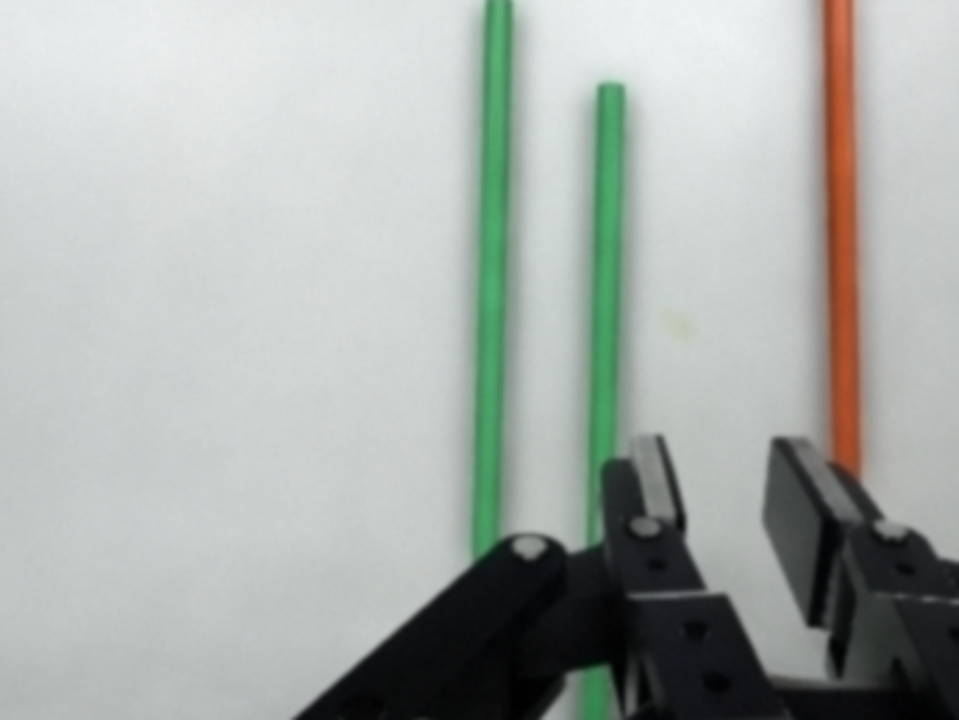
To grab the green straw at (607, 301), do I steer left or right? Left.
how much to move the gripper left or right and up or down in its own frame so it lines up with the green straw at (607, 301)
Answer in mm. 19 mm to the left, 20 mm up.
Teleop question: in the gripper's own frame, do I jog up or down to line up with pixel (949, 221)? Up.
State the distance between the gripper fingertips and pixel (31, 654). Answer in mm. Around 218 mm.
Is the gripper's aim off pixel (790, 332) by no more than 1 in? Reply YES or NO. NO.
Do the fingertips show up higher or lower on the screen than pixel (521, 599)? Higher.
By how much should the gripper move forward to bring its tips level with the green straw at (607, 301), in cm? Around 7.4 cm.
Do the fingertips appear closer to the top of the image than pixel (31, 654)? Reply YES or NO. YES.
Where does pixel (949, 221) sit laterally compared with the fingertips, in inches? 3.3 in to the right.
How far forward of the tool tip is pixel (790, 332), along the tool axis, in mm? Around 81 mm.
